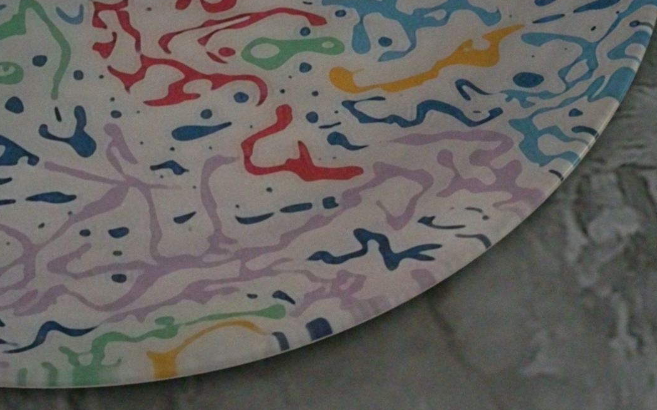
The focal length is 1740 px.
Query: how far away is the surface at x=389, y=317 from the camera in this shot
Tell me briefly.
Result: About 33.5 cm.
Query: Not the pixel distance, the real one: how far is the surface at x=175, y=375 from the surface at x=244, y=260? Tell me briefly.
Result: I'd say 3.2 cm.
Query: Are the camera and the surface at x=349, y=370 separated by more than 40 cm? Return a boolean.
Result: False
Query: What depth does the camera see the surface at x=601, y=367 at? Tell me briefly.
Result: Maybe 33.1 cm.
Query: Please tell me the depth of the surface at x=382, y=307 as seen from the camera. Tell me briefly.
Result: The surface at x=382, y=307 sits about 32.0 cm away.
